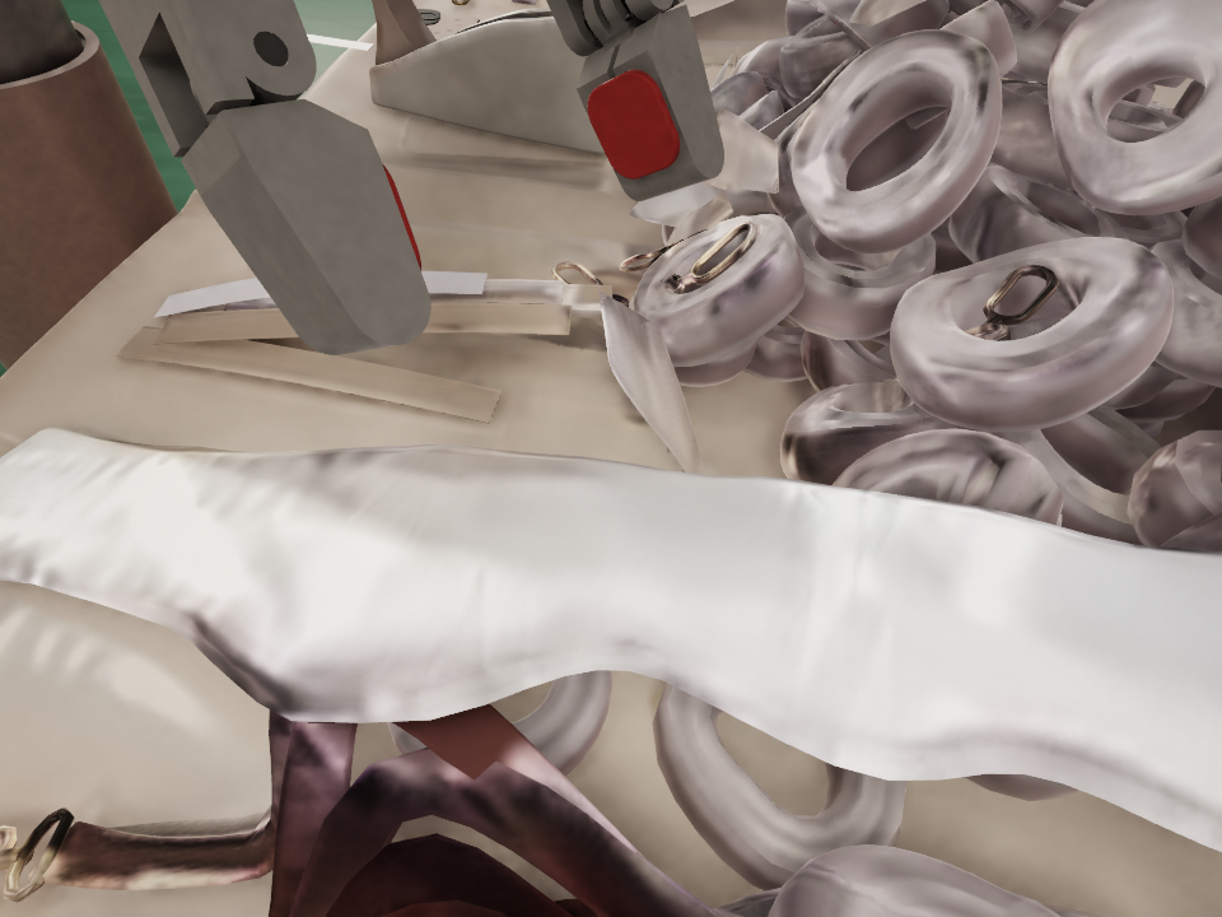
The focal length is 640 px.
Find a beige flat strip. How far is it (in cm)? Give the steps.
Pixel: (339, 380)
Endpoints: (131, 338), (496, 404)
Size in pixels = √((496 - 131)² + (404 - 338)²) = 371 px
True size ≈ 19.8 cm
Depth = focal length · true size / size in pixels = 640 · 19.8 / 371 = 34.2 cm
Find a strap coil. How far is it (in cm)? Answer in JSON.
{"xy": [754, 280], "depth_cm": 28.2}
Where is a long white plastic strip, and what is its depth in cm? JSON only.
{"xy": [782, 628], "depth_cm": 18.7}
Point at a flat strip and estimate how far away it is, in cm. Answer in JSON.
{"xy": [493, 287], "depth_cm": 36.2}
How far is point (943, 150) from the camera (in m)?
0.248
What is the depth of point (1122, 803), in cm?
16.3
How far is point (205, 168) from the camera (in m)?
0.133
